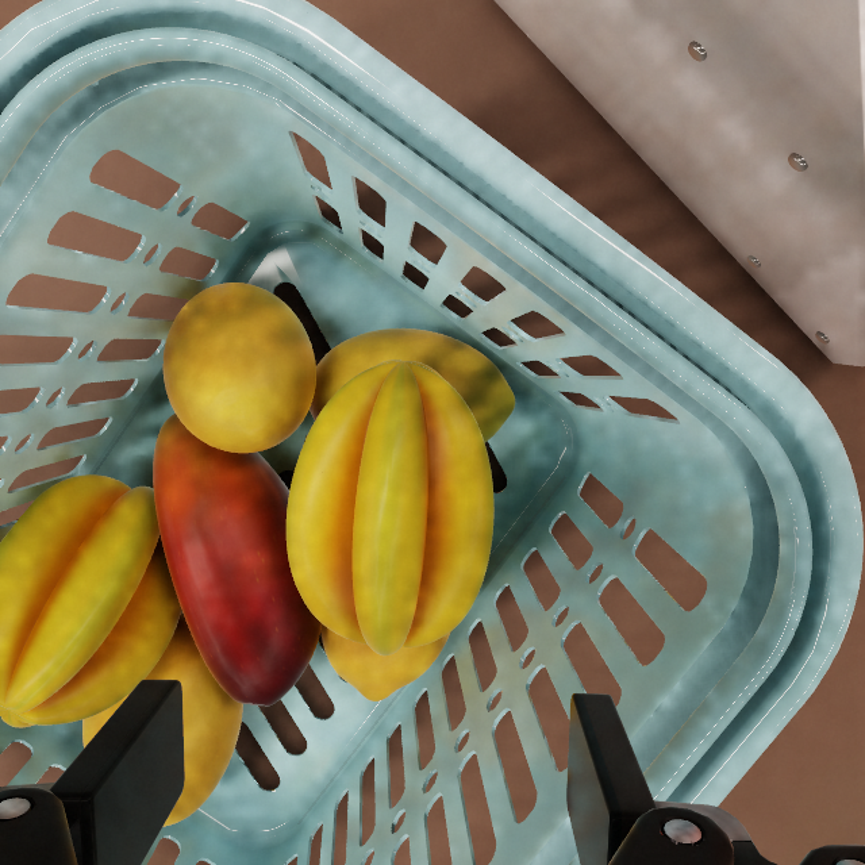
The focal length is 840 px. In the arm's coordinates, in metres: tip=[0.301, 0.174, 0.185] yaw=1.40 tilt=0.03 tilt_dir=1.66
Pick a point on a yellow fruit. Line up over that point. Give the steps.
Yellow fruit: at (414, 544)
Spot straight below the gripper: (396, 553)
Gap right in the picture ≈ 0.006 m
Gap up in the picture ≈ 0.002 m
Picture right, in the arm's axes = (cos(yaw), sin(yaw)) = (cos(1.40), sin(1.40)) = (0.170, 0.985)
Picture up, in the arm's axes = (-sin(yaw), cos(yaw)) = (-0.985, 0.170)
Move = gap right · picture right + gap up · picture up = 0.006 · (0.170, 0.985) + 0.002 · (-0.985, 0.170) = (-0.001, 0.006) m
New position = tip + move = (0.301, 0.174) + (-0.001, 0.006) = (0.300, 0.180) m
Distance to move = √((-0.001)² + 0.006²) = 0.006 m
Lined up to begin with (within 0.02 m)? 0.006 < 0.02, so yes
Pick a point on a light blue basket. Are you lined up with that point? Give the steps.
Light blue basket: at (739, 430)
Spot straight below the gripper: (396, 553)
Gap right in the picture ≈ 0.079 m
Gap up in the picture ≈ 0.050 m
Picture right, in the arm's axes = (cos(yaw), sin(yaw)) = (cos(1.40), sin(1.40)) = (0.170, 0.985)
Picture up, in the arm's axes = (-sin(yaw), cos(yaw)) = (-0.985, 0.170)
Move = gap right · picture right + gap up · picture up = 0.079 · (0.170, 0.985) + 0.050 · (-0.985, 0.170) = (-0.036, 0.086) m
New position = tip + move = (0.301, 0.174) + (-0.036, 0.086) = (0.265, 0.260) m
Distance to move = √((-0.036)² + 0.086²) = 0.093 m
Lined up (within 0.02 m)? 0.093 ≥ 0.02, so no
